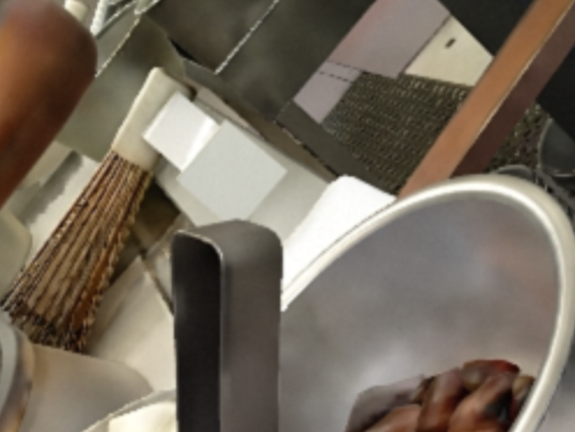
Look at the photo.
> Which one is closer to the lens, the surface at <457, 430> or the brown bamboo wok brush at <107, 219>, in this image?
the surface at <457, 430>
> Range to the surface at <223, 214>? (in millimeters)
689 millimeters
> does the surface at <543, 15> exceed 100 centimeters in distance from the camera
nope
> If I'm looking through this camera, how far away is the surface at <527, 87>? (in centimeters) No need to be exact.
43 centimeters
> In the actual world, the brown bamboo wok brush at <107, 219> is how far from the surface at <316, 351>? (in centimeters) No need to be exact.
52 centimeters
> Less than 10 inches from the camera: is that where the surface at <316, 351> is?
nope
